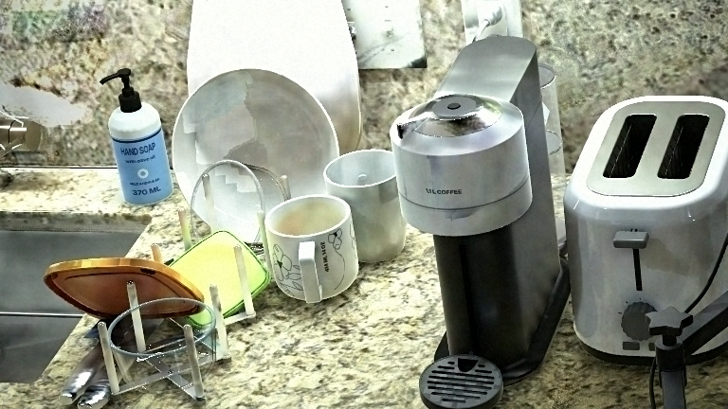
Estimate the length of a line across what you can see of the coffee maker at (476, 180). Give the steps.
Physical size ≈ 35.9 cm
Edges: (457, 56), (509, 386)
Apparent size = √((509 - 457)² + (386 - 56)²) = 334 px
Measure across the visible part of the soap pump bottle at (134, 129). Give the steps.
Physical size ≈ 18.2 cm
Edges: (122, 68), (151, 205)
Apparent size = √((151 - 122)² + (205 - 68)²) = 140 px
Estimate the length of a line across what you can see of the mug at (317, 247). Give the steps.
Physical size ≈ 9.9 cm
Edges: (270, 255), (355, 241)
Apparent size = √((355 - 270)² + (255 - 241)²) = 86 px
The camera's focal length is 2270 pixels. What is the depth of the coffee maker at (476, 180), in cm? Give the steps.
Distance = focal length × physical size / apparent size = 2270 × 35.9 / 334 = 244.0 cm
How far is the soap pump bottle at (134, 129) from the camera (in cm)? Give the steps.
Distance = focal length × physical size / apparent size = 2270 × 18.2 / 140 = 295.1 cm
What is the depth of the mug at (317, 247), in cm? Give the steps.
Distance = focal length × physical size / apparent size = 2270 × 9.9 / 86 = 261.3 cm
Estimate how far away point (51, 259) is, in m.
2.957
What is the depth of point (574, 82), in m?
2.759
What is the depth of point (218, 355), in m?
2.525
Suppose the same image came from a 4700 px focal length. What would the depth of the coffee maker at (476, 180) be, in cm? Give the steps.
Distance = focal length × physical size / apparent size = 4700 × 35.9 / 334 = 505.2 cm
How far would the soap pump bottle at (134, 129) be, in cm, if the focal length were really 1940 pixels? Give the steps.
Distance = focal length × physical size / apparent size = 1940 × 18.2 / 140 = 252.2 cm
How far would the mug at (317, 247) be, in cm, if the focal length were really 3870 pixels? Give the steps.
Distance = focal length × physical size / apparent size = 3870 × 9.9 / 86 = 445.5 cm
